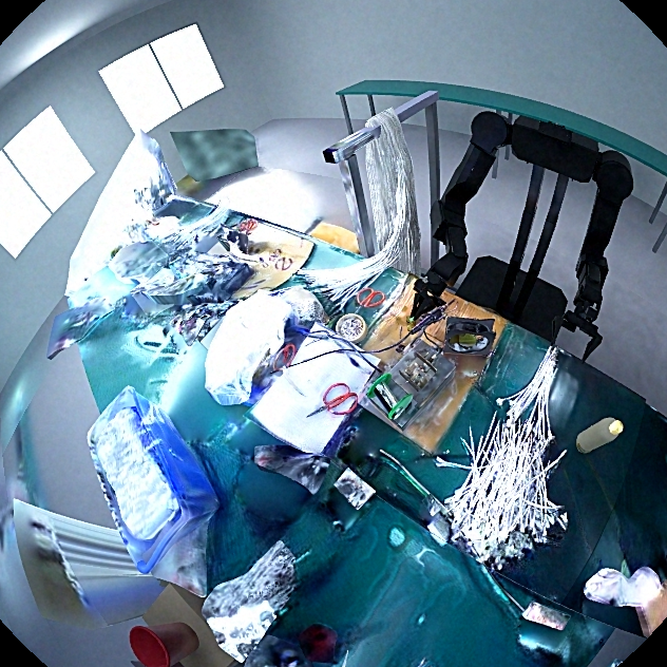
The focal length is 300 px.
Question: So how far away from us is the point at x=608, y=230 in this picture (m)?
Answer: 0.621 meters.

Question: Which of the point at x=168, y=432 and the point at x=545, y=365 is at the greater distance from the camera?
Answer: The point at x=168, y=432.

Question: In this picture, how far from the camera is the point at x=227, y=325 (m)?
Answer: 0.914 meters.

Question: Please report the distance between the lens and the point at x=311, y=394. Give it in m.
Answer: 0.804 meters.

Question: depth check: the point at x=470, y=373 beyond the point at x=294, y=248?
Answer: No.

Question: Not the pixel distance, the real one: how far is the point at x=294, y=248 from the point at x=545, y=365 (m)?
Answer: 1.020 meters.

